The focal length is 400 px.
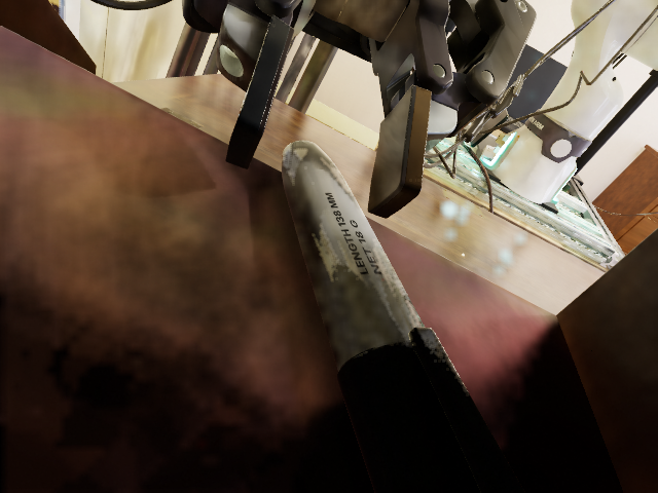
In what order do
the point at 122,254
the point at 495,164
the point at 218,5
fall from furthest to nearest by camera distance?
the point at 495,164
the point at 218,5
the point at 122,254

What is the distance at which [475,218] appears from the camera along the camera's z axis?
2.113 ft

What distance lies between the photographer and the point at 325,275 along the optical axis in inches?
3.53

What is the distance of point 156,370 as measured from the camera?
7.0cm

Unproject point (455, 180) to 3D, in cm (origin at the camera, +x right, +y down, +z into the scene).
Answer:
(25.6, -13.4, 80.8)

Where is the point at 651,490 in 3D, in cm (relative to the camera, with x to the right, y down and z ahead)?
(7.2, 5.5, 8.9)

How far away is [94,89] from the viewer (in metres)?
0.131

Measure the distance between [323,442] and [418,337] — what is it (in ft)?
0.086

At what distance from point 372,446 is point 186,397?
3.2 cm

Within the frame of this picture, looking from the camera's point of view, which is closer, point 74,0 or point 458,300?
point 458,300

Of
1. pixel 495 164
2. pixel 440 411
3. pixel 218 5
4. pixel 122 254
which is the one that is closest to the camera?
pixel 440 411

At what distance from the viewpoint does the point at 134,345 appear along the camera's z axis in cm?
7.2

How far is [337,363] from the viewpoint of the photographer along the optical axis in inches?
3.05

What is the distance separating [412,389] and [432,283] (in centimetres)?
6.5

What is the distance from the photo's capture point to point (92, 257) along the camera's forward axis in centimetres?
8.2

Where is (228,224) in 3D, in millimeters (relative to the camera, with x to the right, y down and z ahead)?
(-27, -6, 108)

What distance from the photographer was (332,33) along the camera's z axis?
9.83 inches

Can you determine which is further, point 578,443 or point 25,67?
point 25,67

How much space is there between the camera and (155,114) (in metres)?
0.135

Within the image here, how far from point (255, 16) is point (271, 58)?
17 millimetres

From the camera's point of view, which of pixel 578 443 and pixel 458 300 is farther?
pixel 458 300

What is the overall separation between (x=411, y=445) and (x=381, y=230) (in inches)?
3.43

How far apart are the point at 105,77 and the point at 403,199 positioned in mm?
1266
